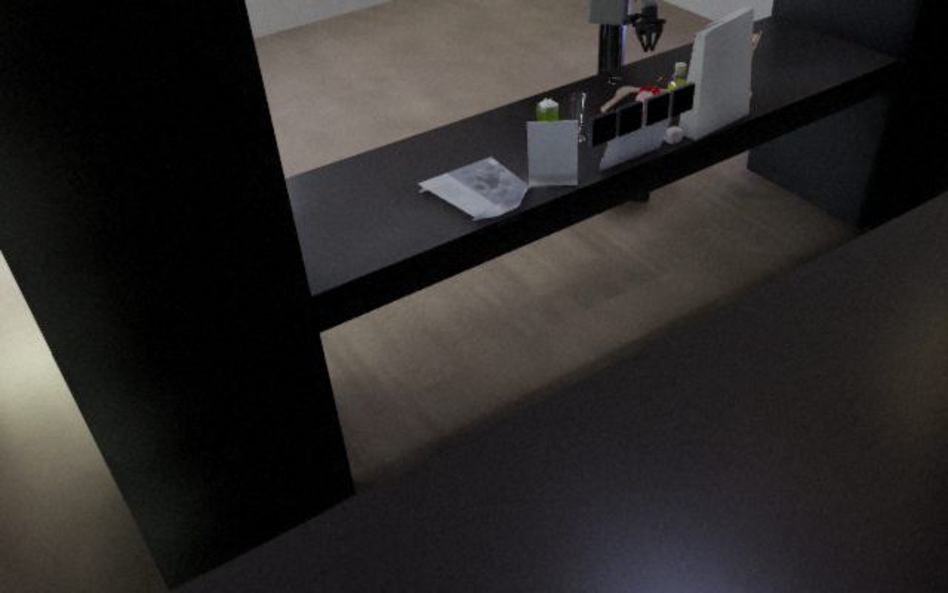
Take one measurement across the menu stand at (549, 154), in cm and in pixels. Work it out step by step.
Actual size: about 14.4 cm
Edges: (529, 154), (577, 154)
Size in the image = 577 - 529 = 48 px
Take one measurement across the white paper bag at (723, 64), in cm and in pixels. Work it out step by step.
Actual size: about 37.4 cm
Edges: (711, 131), (733, 12)
Size in the image = sqrt((733 - 711)^2 + (131 - 12)^2) = 121 px
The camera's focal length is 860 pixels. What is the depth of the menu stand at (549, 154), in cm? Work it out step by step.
Depth = focal length * actual size / size in the image = 860 * 14.4 / 48 = 258.0 cm
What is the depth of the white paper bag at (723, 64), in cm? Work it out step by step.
Depth = focal length * actual size / size in the image = 860 * 37.4 / 121 = 265.8 cm
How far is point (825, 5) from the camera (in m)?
3.354
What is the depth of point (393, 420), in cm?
294.0
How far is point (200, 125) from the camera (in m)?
1.813
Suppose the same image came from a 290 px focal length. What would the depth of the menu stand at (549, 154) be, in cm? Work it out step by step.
Depth = focal length * actual size / size in the image = 290 * 14.4 / 48 = 87.0 cm
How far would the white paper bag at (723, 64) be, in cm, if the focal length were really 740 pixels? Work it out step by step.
Depth = focal length * actual size / size in the image = 740 * 37.4 / 121 = 228.7 cm
